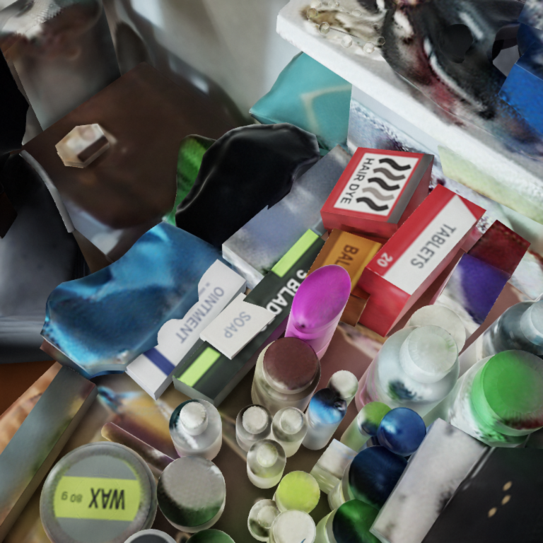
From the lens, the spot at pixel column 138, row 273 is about 614 mm away.
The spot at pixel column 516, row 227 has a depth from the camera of 598 mm.
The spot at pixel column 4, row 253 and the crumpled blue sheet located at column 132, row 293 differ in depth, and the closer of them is the crumpled blue sheet located at column 132, row 293.
